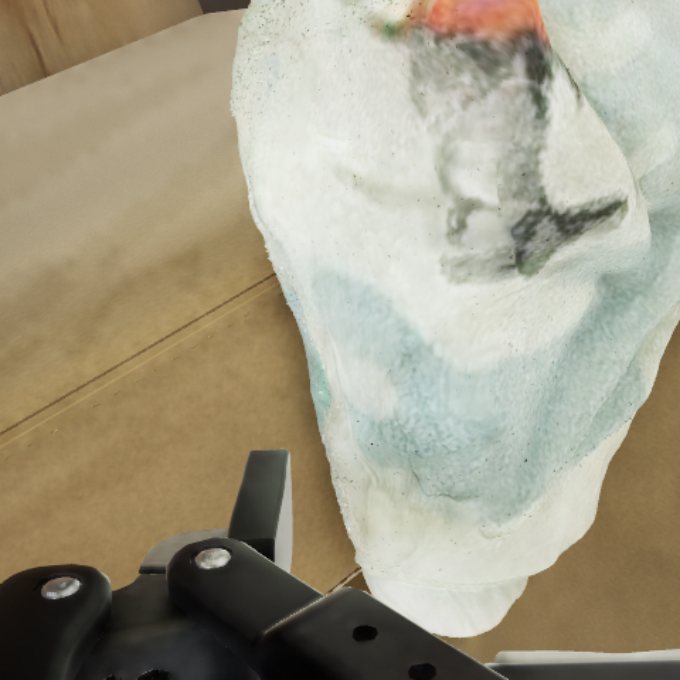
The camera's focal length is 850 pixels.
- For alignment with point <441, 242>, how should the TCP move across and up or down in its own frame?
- left 1.0 centimetres; up 4.1 centimetres
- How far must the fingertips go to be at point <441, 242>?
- 5.2 centimetres
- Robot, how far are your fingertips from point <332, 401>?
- 5.8 centimetres
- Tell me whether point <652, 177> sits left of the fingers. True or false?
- false
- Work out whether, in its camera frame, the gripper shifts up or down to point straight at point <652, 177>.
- up
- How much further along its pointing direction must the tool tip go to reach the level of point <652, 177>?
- 6.5 centimetres
